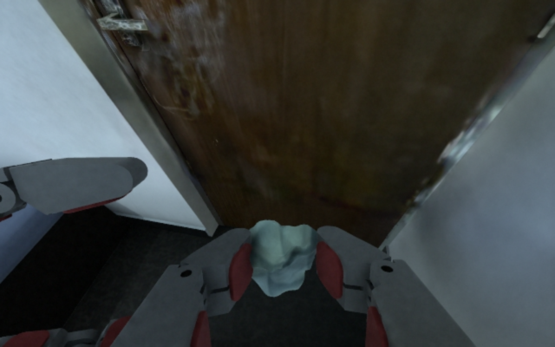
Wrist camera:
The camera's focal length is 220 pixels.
> Which is closer to where the photo was taken from, the crumpled light blue cloth at <284, 250> or the spot at pixel <27, 259>?
A) the crumpled light blue cloth at <284, 250> B) the spot at pixel <27, 259>
A) the crumpled light blue cloth at <284, 250>
> Give the depth of the spot at pixel <128, 175> relative to the camera.
A) 59 mm B) 256 mm C) 123 mm D) 532 mm
C) 123 mm
> Please estimate how far the crumpled light blue cloth at <284, 250> lies from the spot at pixel <257, 277>.
A) 38 mm B) 58 mm C) 25 mm D) 90 mm
A) 38 mm
> Tell me how far into the scene the spot at pixel <227, 93> sits, measured from the camera.
A) 1902 mm B) 3520 mm C) 1028 mm D) 555 mm
D) 555 mm
> What is the distance between the spot at pixel <133, 178> and the spot at pixel <227, 93>, measured point to point?
A) 480 mm B) 257 mm
A) 480 mm
> From where this photo was taken, how far away is the spot at pixel <254, 278>?
A) 167 mm B) 84 mm
A) 167 mm
> Please report the distance between the lens and the spot at pixel <257, 277>.
A) 165 mm B) 279 mm C) 471 mm
A) 165 mm
